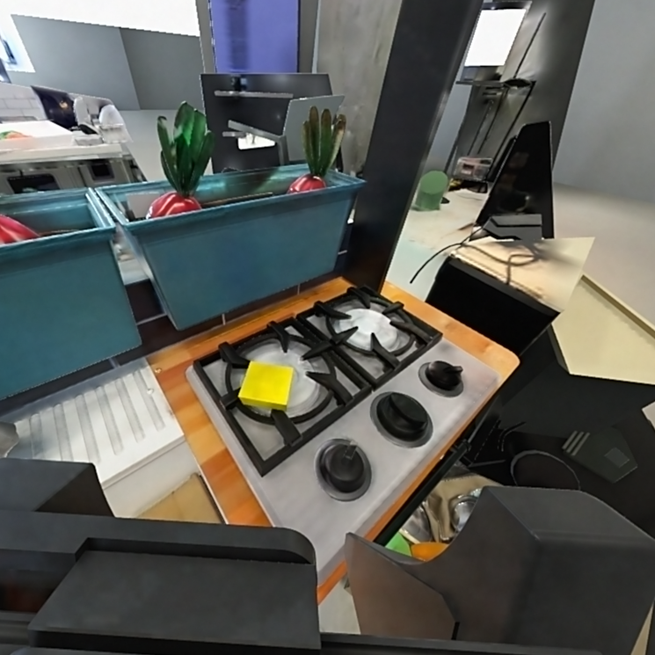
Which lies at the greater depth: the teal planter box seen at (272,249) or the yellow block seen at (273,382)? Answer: The teal planter box
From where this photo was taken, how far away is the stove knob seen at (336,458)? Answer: 8.5 inches
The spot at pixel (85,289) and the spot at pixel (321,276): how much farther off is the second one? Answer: 10.7 inches
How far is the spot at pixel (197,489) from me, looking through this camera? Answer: 10.6 inches
